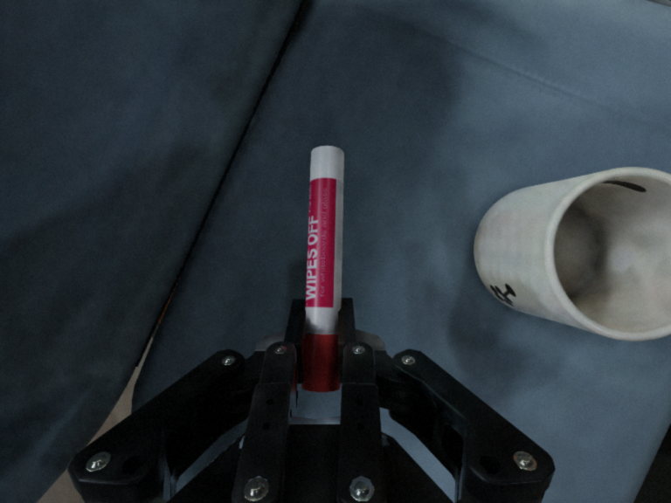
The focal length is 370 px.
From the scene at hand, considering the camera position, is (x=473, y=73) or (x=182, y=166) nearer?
(x=182, y=166)

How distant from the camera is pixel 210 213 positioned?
0.300 meters

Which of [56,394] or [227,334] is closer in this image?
[56,394]

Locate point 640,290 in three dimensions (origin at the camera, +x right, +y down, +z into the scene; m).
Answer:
(0.186, 0.024, 0.223)

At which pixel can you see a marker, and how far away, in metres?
(325, 189), 0.176 metres

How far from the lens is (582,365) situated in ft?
0.929

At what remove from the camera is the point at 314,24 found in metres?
0.291

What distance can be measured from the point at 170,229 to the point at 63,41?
0.131m

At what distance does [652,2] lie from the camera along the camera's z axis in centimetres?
24.1

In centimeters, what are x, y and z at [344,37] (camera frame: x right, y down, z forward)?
(0.7, -16.7, 28.5)

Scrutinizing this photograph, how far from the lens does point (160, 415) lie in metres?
0.113

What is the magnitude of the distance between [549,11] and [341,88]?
153 millimetres

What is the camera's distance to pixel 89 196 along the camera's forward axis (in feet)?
0.631

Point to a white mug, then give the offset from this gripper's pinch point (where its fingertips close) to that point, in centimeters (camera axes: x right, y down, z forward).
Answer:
[571,245], offset (18.6, -3.7, 9.0)

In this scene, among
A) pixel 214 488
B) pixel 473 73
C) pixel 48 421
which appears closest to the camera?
pixel 214 488

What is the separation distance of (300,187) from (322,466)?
0.219 metres

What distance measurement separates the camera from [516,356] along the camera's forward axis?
0.935 ft

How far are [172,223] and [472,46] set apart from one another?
0.255m

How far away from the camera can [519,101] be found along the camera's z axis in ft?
0.909
